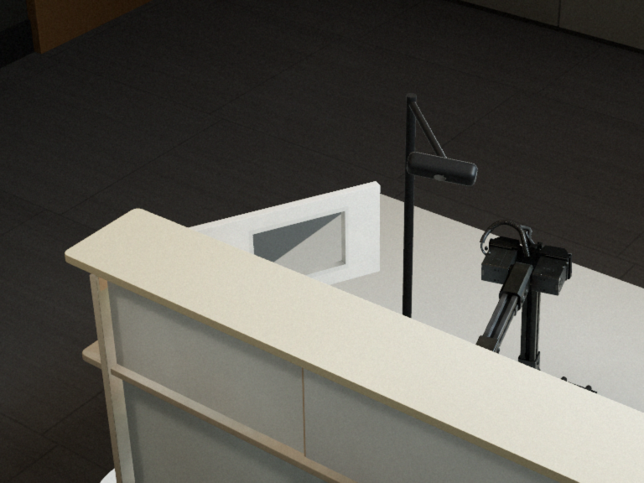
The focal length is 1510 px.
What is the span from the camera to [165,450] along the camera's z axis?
5.751ft

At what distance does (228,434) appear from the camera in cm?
166.2

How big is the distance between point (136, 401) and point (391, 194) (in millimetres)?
1960

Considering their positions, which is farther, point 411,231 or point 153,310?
point 411,231

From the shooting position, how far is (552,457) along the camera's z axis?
136.9 centimetres

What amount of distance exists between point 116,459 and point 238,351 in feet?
0.980

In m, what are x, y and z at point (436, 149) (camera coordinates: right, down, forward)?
(0.148, -0.119, 1.957)

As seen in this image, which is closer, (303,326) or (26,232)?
(303,326)

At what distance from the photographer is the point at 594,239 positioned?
3.462 metres

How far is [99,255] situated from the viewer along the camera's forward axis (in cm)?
166.6

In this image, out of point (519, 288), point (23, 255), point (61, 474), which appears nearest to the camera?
point (519, 288)

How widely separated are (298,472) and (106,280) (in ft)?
0.977

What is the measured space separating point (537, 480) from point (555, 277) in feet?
1.676

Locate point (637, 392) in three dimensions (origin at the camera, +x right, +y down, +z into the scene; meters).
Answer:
(0.478, 0.229, 2.288)

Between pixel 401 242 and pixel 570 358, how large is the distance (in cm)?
42.4

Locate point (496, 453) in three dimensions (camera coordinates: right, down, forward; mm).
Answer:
(161, 194, 1388)

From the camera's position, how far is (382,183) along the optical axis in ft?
12.111

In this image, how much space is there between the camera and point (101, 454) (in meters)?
2.847

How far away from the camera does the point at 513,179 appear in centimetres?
370.0

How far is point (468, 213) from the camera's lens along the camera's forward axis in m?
3.566

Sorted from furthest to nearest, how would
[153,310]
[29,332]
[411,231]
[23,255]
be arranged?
[23,255] → [29,332] → [411,231] → [153,310]

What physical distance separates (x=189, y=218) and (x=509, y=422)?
221.8cm

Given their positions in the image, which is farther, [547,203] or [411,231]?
[547,203]
